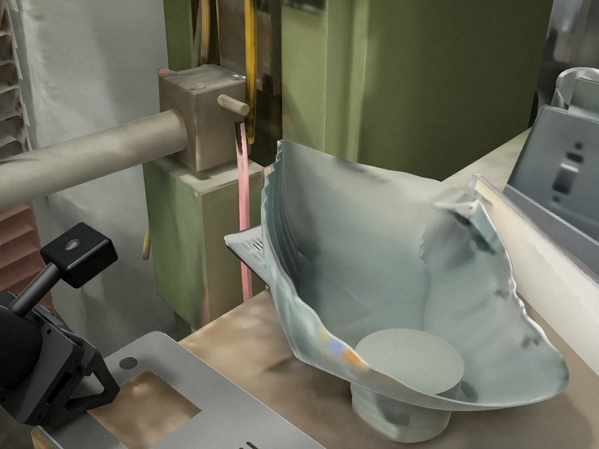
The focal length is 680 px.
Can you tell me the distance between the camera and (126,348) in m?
0.619

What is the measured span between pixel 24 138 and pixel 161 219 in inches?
23.25

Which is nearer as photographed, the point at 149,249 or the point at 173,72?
the point at 173,72

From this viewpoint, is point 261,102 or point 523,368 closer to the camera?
point 523,368

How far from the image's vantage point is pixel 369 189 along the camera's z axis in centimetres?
83.7

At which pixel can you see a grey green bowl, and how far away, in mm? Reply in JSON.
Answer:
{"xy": [441, 280], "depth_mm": 759}

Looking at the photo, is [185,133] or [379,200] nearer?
[379,200]

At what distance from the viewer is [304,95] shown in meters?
0.931

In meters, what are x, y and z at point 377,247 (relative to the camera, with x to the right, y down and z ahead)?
(0.090, 0.027, 0.781)

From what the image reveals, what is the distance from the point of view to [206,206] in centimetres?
98.5

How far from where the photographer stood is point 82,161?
0.891 m

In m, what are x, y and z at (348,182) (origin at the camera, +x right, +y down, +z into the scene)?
(0.061, -0.052, 0.837)

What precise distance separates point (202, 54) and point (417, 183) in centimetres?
42.7

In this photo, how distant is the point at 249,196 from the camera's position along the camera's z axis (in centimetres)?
103.9

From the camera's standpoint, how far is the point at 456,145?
113.0cm

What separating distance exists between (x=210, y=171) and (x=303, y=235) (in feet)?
1.086

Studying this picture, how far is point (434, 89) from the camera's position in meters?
1.023

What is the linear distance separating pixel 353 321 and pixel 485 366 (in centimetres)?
12.6
